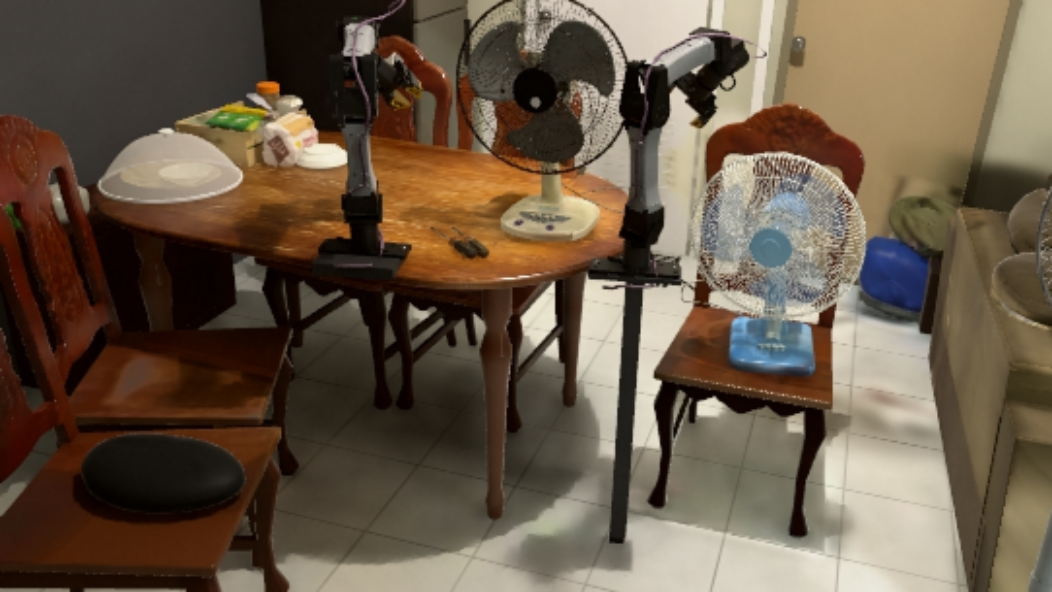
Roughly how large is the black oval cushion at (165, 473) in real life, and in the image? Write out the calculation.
True size ≈ 29.9 cm
Edge pixels: (81, 473), (244, 473)
Size in pixels = 244 − 81 = 163 px
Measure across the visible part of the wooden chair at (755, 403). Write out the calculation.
True size ≈ 41.8 cm
Edge pixels: (659, 385), (824, 417)
Size in pixels = √((824 − 659)² + (417 − 385)²) = 168 px
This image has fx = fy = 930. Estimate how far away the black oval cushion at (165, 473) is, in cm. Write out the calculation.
Distance from the camera = focal length × true size / size in pixels = 930 × 29.9 / 163 = 170.6 cm
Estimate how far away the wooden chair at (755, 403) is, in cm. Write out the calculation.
Distance from the camera = focal length × true size / size in pixels = 930 × 41.8 / 168 = 231.4 cm
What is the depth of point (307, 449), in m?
2.68
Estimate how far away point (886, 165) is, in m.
3.78
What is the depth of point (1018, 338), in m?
2.11
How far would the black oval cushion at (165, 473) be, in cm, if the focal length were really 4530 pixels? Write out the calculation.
Distance from the camera = focal length × true size / size in pixels = 4530 × 29.9 / 163 = 831.0 cm
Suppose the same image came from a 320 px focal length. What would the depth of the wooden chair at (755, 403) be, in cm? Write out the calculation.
Distance from the camera = focal length × true size / size in pixels = 320 × 41.8 / 168 = 79.6 cm
